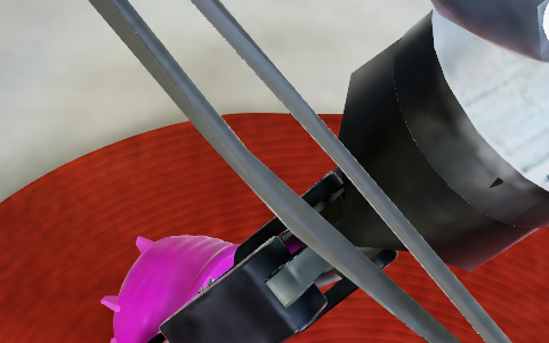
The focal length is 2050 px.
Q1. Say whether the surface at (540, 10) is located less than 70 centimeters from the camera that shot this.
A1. yes

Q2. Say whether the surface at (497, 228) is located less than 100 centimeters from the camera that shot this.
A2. yes

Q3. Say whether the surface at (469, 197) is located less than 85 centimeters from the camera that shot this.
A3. yes

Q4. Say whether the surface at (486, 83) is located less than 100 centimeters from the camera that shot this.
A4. yes

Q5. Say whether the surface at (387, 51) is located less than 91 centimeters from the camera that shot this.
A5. yes

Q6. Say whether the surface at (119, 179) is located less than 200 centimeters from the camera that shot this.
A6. yes

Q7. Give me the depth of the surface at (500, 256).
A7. about 80.7 centimeters

